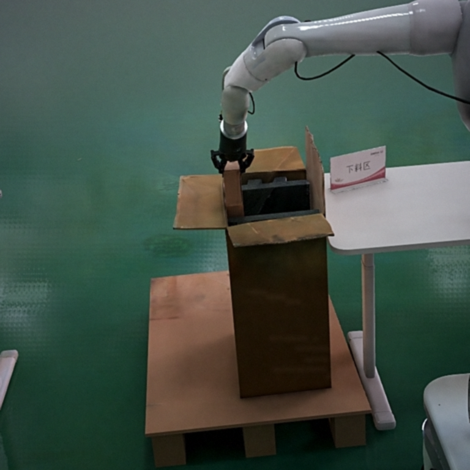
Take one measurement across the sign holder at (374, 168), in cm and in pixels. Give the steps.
True span ≈ 11.9 cm
Opposite edges: (353, 152), (361, 187)
Apparent span = √((361 − 353)² + (187 − 152)²) = 36 px
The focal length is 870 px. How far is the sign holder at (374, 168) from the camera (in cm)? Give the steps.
Depth = focal length × true span ÷ apparent span = 870 × 11.9 ÷ 36 = 287.6 cm
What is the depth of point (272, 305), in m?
2.484
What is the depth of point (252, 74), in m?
1.983
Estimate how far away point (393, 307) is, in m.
3.308
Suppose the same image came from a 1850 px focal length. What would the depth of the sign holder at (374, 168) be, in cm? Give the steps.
Depth = focal length × true span ÷ apparent span = 1850 × 11.9 ÷ 36 = 611.5 cm
